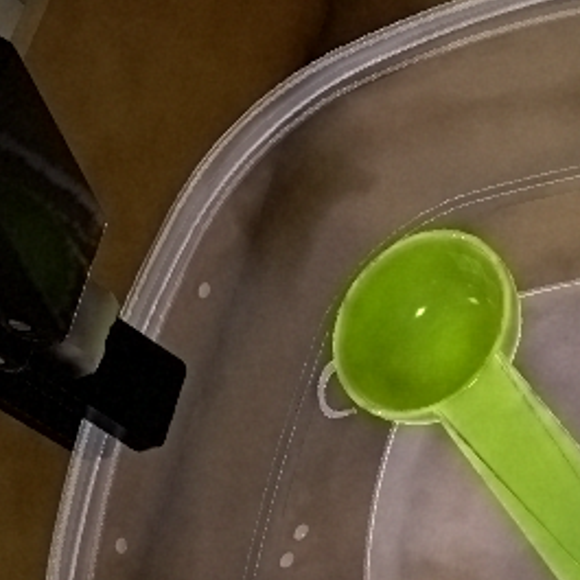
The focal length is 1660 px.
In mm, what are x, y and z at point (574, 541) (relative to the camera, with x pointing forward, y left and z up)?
(302, -52, -46)

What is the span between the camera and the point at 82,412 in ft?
1.102

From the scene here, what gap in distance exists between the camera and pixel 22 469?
47.0 cm

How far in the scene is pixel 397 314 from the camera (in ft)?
1.188

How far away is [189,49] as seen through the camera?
546 millimetres

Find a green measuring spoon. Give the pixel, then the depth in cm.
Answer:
(423, 366), 35.7 cm

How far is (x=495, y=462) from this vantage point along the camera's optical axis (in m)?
0.318

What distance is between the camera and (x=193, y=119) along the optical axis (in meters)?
0.544

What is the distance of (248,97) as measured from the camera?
567 millimetres

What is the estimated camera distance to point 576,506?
1.001 feet
